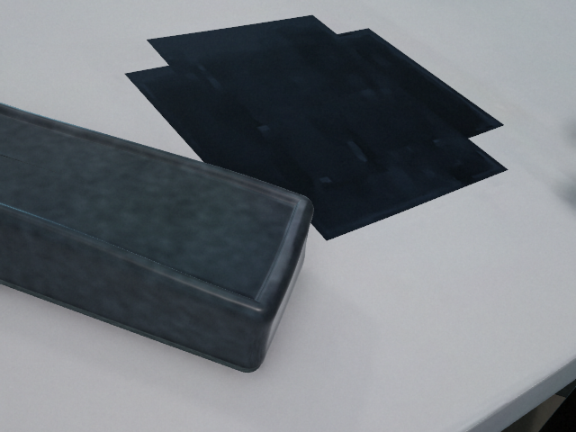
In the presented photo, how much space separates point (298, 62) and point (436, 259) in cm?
13.7

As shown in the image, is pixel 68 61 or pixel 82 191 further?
pixel 68 61

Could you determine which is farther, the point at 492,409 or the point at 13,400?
the point at 492,409

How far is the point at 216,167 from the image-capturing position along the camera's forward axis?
0.651ft

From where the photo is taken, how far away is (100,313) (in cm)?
17.8

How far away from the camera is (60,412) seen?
0.522 ft

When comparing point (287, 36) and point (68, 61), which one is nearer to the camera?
point (68, 61)

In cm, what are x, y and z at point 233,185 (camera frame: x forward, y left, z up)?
(19.6, 1.7, 0.9)

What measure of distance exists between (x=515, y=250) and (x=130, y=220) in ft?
0.46

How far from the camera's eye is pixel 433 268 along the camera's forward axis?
22.1 cm

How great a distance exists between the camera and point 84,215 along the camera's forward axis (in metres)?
0.17

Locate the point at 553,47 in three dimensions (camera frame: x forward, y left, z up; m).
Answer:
(0.383, -0.159, 0.101)

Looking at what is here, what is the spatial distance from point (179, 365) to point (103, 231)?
4.2cm

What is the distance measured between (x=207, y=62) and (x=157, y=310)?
0.16 metres

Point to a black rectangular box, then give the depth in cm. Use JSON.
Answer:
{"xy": [212, 256], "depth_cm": 17.2}

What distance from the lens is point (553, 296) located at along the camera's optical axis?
8.66 inches

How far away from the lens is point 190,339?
6.83 inches

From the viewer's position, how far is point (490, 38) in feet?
1.24
